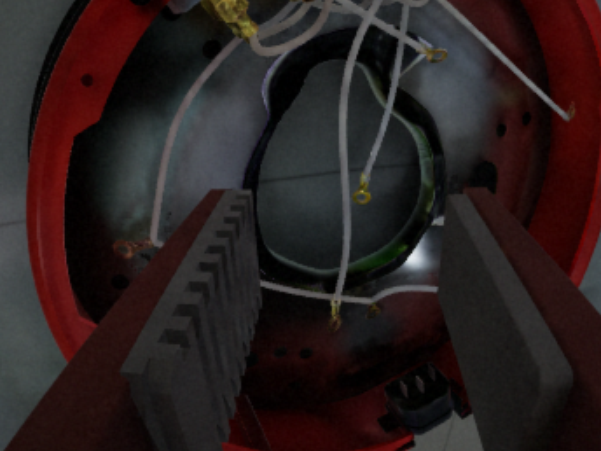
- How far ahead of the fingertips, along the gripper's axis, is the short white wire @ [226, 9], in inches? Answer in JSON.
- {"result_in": 1.8}
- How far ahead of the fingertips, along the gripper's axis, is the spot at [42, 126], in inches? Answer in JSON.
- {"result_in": 0.9}
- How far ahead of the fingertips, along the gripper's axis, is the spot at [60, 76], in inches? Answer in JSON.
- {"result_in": 0.9}
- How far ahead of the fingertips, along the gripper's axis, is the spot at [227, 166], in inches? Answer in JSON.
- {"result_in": 3.1}
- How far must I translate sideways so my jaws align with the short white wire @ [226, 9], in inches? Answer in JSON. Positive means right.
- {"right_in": -1.1}
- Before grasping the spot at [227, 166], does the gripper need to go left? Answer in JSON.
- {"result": true}
